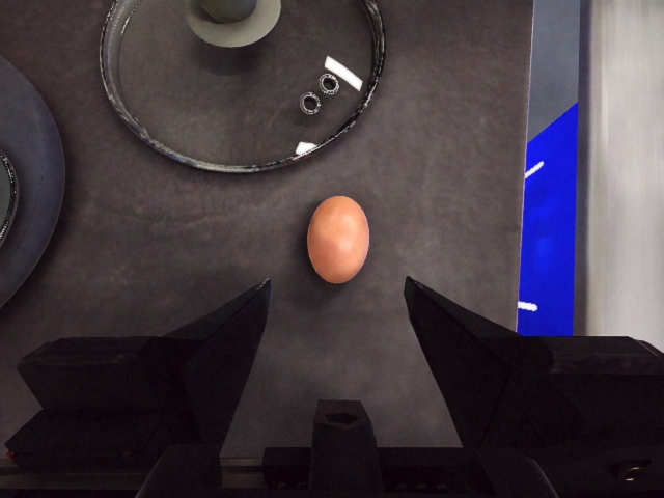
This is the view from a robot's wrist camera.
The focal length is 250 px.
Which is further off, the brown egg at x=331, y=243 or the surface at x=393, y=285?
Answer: The surface at x=393, y=285
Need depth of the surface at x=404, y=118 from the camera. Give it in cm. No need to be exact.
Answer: 21 cm
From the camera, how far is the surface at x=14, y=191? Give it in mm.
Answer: 140 mm
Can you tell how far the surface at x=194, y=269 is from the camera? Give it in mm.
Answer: 190 mm
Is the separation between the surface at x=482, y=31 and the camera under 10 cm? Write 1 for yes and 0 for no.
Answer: 0
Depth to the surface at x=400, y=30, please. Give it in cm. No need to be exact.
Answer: 23 cm
